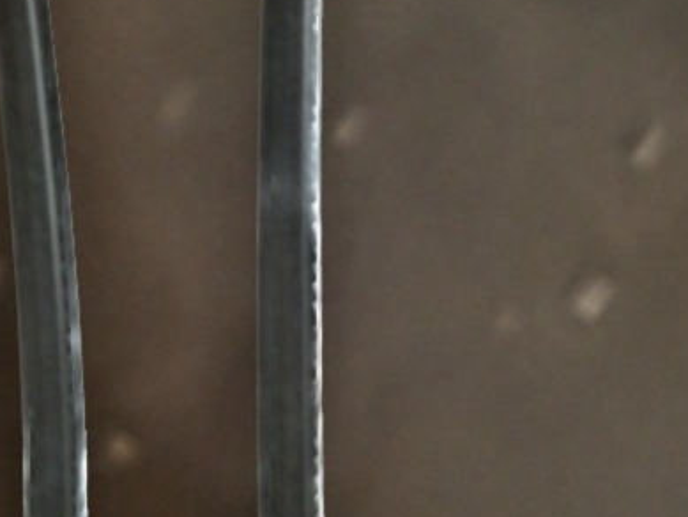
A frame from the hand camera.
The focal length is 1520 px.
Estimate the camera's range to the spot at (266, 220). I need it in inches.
6.5in
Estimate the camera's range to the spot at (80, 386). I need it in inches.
6.6in
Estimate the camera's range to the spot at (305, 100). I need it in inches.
6.4in
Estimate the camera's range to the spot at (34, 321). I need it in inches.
6.4in
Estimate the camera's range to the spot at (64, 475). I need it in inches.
6.6in
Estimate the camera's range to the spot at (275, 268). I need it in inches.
6.5in
